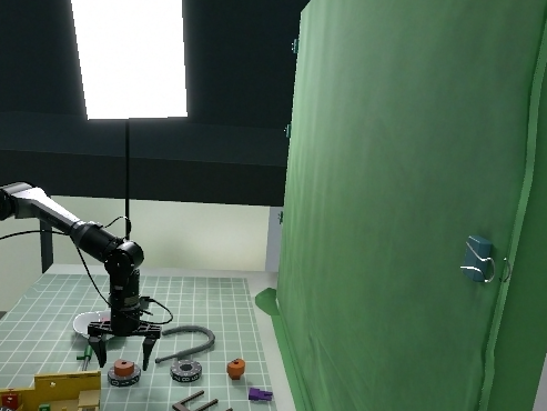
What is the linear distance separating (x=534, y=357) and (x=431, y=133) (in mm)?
228

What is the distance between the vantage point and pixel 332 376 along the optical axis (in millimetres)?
797

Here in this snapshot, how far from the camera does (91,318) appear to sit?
1.181 m

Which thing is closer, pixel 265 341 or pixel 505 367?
pixel 505 367

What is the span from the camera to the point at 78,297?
1343 millimetres

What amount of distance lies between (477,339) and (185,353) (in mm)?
813

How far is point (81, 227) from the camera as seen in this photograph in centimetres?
90.4

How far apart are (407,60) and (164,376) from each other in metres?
0.792

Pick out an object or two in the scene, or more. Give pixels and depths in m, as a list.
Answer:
- shackle (183, 353): 1.072 m

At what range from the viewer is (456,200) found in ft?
1.423

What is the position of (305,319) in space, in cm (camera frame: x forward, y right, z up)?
(101.7, 6.9, -24.6)

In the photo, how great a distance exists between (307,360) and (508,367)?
62.0 centimetres

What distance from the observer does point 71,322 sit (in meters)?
1.194

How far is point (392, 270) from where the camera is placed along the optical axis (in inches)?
22.36

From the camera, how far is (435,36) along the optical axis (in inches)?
19.32

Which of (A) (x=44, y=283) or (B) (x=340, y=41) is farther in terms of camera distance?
(A) (x=44, y=283)

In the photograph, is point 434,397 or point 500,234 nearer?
point 500,234

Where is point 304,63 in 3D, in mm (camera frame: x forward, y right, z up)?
(1164, 74, 341)
